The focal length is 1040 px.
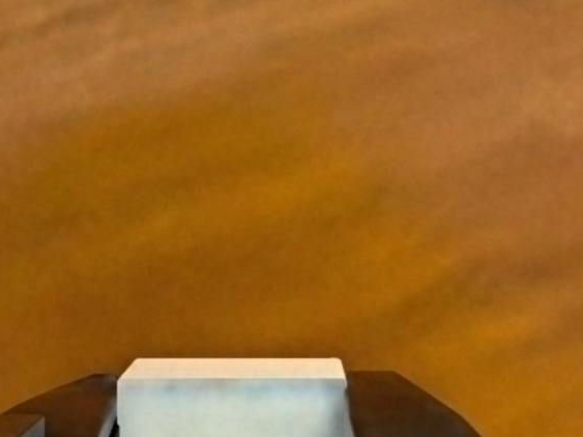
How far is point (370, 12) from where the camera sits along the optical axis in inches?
6.93

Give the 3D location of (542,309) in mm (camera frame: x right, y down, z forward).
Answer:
(43, 15, 176)

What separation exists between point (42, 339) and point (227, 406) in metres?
0.052

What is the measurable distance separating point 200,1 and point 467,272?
6.5 cm

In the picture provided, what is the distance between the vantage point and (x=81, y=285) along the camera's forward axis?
0.177 metres

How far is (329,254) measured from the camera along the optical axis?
0.579ft

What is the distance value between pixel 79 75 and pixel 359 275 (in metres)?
0.059

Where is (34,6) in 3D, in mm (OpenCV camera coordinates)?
(-44, -36, 177)

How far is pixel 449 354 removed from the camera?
0.176 m

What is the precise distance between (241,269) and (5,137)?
0.046 m

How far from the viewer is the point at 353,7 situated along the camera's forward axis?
0.578 feet

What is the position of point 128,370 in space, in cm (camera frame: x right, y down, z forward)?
(-2.2, 2.1, 14.4)

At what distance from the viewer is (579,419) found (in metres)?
0.176

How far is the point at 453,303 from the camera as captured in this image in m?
0.176

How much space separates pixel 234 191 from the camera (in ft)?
0.579

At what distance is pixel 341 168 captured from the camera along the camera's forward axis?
0.176 metres
